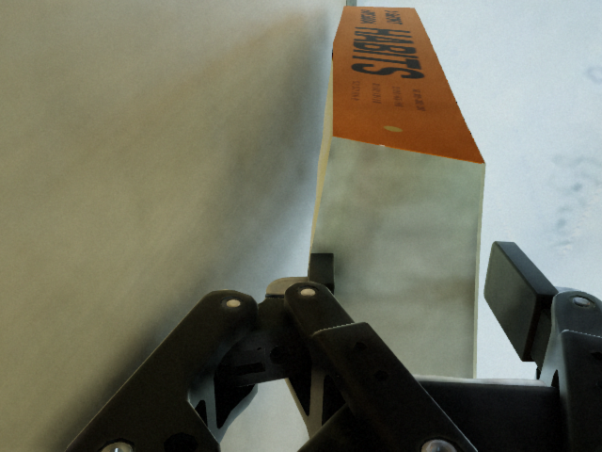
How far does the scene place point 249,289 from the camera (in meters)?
0.189

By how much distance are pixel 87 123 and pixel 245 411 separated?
151 mm

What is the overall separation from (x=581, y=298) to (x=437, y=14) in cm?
35.0

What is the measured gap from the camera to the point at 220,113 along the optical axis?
143mm

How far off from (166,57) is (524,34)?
38.3 cm

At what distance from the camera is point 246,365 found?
12.2cm

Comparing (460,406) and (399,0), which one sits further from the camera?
(399,0)

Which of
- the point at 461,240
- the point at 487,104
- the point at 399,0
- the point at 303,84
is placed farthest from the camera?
the point at 487,104

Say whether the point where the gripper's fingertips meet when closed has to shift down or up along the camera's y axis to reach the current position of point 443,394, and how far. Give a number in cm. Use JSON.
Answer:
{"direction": "down", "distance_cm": 2.0}

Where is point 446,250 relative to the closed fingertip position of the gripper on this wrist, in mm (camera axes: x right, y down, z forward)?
(6, -4, -25)

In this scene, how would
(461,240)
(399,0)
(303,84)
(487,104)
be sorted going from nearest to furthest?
(461,240), (303,84), (399,0), (487,104)

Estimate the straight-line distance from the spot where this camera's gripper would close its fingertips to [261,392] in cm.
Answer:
10.1

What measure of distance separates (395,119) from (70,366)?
108 mm

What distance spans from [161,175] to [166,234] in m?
0.015

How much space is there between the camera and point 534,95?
42.8cm

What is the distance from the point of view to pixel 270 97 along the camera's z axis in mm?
192

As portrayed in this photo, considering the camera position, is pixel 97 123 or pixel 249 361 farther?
pixel 249 361

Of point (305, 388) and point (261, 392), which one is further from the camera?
point (261, 392)

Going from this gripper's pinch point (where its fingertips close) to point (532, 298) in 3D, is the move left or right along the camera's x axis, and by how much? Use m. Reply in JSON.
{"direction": "right", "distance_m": 0.025}

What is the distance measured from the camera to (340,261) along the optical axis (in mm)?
151

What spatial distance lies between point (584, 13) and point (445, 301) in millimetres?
348

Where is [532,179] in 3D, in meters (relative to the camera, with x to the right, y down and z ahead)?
(0.224, -0.045, 0.471)

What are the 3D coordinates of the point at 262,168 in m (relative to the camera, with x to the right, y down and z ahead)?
(-0.015, -0.023, 0.191)

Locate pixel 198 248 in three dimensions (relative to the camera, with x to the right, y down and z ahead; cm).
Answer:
(-2.9, 0.6, 13.6)

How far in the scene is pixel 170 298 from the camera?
0.123 m

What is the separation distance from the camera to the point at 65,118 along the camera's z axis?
0.258 ft

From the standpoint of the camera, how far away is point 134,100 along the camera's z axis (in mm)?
98
